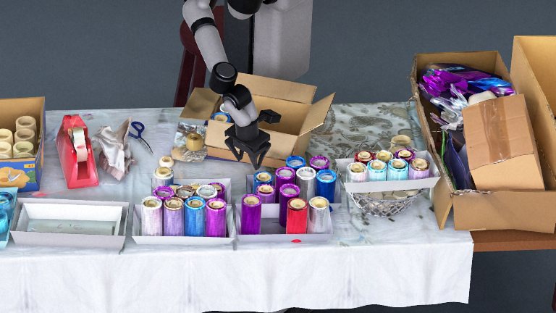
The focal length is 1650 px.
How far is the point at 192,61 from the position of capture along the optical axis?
5.822 meters

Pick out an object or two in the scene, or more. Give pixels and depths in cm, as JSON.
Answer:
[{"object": "blue cylinder", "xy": [323, 186], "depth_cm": 426.3}, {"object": "closed cardboard box", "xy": [500, 161], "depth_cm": 418.3}, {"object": "pale pink cylinder", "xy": [153, 218], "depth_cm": 414.9}, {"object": "red tape dispenser", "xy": [83, 164], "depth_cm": 440.8}, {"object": "purple cylinder", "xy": [254, 211], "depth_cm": 416.7}, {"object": "empty tray", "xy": [61, 242], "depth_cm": 415.4}]

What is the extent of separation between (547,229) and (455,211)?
0.253m

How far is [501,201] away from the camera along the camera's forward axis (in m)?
4.218

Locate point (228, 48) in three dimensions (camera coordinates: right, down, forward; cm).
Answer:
(-14.5, -31.5, 481.5)

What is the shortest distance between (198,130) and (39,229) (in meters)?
0.595

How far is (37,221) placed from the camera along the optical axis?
4.240 metres

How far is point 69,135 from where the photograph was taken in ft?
14.551

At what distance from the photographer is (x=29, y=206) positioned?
4241mm

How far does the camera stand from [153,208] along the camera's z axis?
4.130 m

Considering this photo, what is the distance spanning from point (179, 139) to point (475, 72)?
86.5cm

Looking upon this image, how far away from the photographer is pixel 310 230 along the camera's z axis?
4.207m

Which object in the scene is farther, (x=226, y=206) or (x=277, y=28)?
(x=277, y=28)

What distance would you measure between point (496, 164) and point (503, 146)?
5.8cm

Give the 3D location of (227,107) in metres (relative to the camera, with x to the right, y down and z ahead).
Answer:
(-0.124, -0.120, 4.060)

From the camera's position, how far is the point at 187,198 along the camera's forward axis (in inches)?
164.35

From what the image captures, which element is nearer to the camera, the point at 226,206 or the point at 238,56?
the point at 226,206
